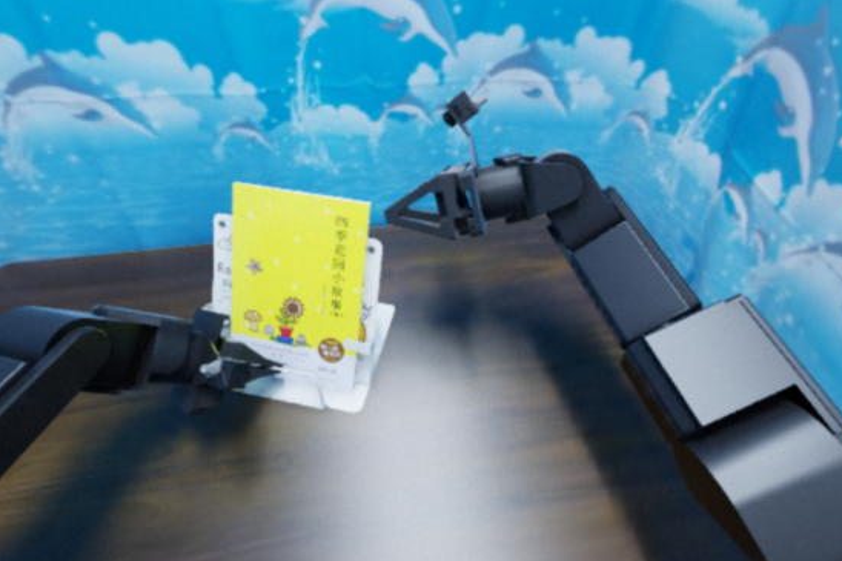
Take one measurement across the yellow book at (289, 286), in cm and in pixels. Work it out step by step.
Real span: about 16.2 cm
Opposite edges: (232, 281), (362, 293)
Span in the image = sqrt((362 - 232)^2 + (293 - 281)^2) = 131 px
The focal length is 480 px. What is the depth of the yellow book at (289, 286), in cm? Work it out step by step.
Depth = focal length * real span / span in the image = 480 * 16.2 / 131 = 59.4 cm
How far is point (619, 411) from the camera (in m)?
0.583
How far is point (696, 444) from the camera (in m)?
0.361
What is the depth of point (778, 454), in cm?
33.1
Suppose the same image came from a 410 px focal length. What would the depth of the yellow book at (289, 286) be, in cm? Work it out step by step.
Depth = focal length * real span / span in the image = 410 * 16.2 / 131 = 50.7 cm
